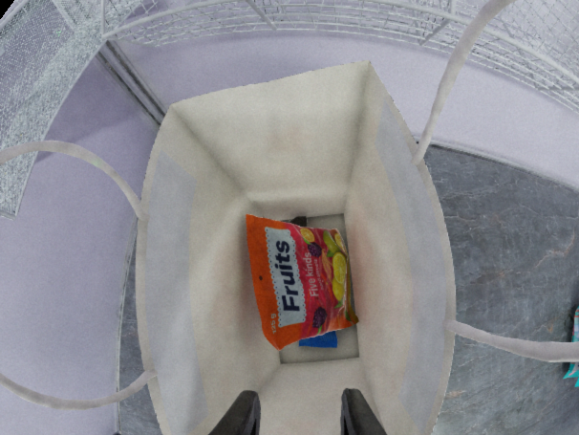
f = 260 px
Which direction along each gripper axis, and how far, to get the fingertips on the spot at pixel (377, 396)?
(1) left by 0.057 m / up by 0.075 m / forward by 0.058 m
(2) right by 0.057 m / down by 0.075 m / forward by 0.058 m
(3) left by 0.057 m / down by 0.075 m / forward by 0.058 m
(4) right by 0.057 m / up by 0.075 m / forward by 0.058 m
2
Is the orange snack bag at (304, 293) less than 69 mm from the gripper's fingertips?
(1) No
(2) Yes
1
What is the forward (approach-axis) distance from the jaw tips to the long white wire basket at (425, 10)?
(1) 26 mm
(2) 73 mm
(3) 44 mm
3
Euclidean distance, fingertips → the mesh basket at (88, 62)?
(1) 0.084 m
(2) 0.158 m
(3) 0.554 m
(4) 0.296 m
4
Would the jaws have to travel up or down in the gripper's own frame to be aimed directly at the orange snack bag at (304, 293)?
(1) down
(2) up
1
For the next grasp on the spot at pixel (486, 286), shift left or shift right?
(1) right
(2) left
1
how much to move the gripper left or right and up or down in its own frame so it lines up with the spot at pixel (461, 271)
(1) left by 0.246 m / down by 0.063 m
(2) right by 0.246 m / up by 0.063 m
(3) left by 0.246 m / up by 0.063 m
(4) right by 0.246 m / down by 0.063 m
4
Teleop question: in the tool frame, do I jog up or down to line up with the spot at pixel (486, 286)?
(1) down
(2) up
1
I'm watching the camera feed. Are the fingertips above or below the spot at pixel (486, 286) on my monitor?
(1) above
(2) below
2
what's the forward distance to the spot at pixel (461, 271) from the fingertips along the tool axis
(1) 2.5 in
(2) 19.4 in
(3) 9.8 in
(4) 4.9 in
3
